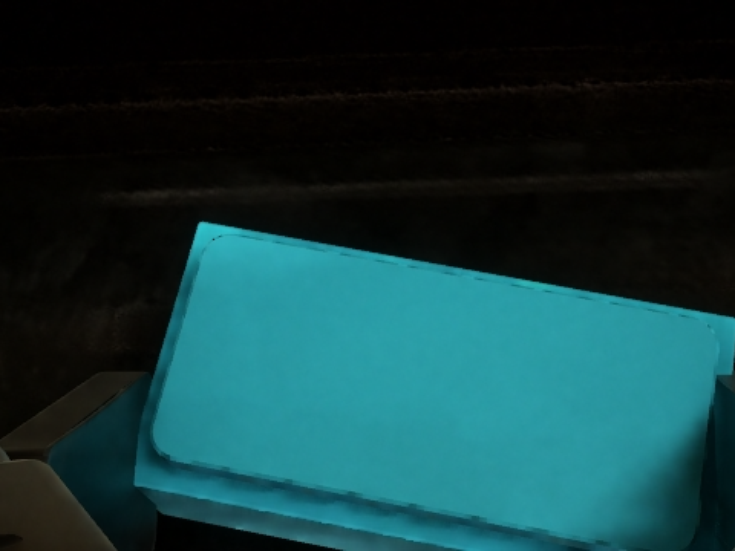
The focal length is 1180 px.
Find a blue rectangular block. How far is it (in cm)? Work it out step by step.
Position in the image: (310, 389)
Edges: (156, 364), (716, 466)
Span in pixels = sqrt((716 - 156)**2 + (466 - 364)**2) = 569 px
True span ~ 6.1 cm
Depth = focal length * true span / span in pixels = 1180 * 6.1 / 569 = 12.7 cm
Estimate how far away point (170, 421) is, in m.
0.126
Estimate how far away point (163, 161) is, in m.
0.175
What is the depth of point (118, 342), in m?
0.164
